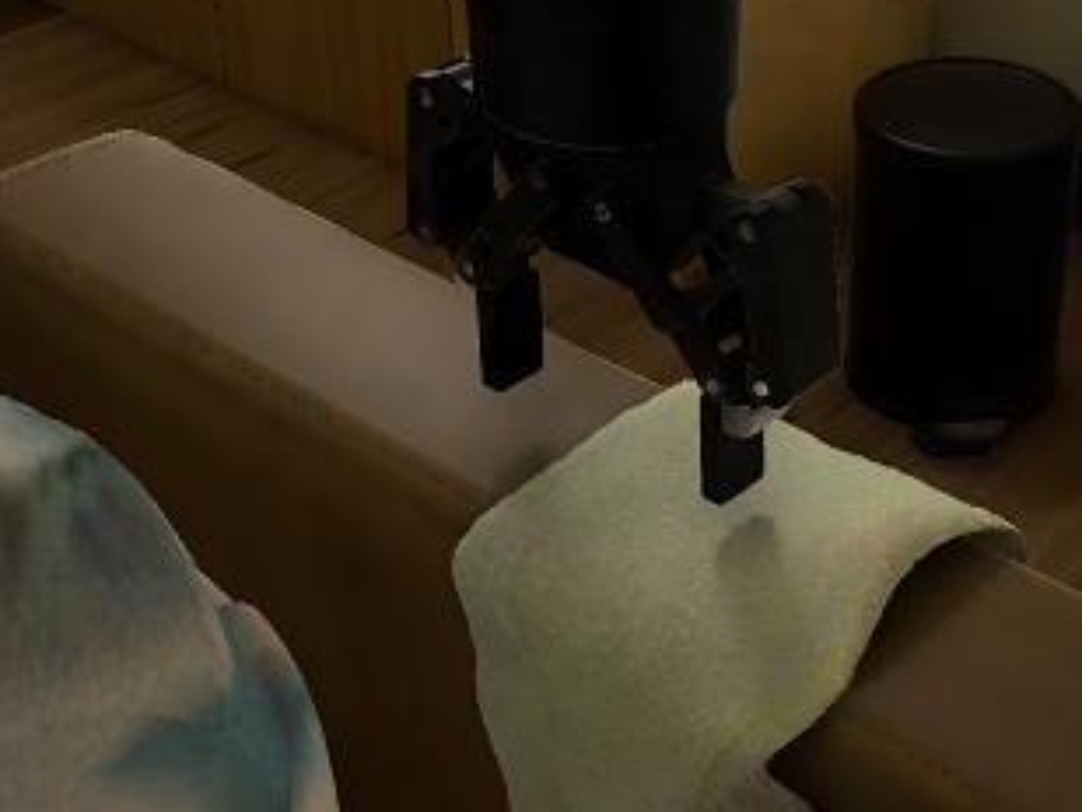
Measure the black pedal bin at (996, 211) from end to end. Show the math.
Actual size ≈ 36.4 cm
Endpoints: (958, 458), (969, 56)
Apparent size = √((969 − 958)² + (458 − 56)²) = 402 px
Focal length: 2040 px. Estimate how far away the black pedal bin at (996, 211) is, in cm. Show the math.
Distance = focal length × actual size ÷ apparent size = 2040 × 36.4 ÷ 402 = 184.7 cm
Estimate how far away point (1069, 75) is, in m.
2.12
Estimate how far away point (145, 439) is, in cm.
74.3
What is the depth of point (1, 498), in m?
0.39
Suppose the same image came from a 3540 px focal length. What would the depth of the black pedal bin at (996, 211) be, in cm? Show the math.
Distance = focal length × actual size ÷ apparent size = 3540 × 36.4 ÷ 402 = 320.5 cm
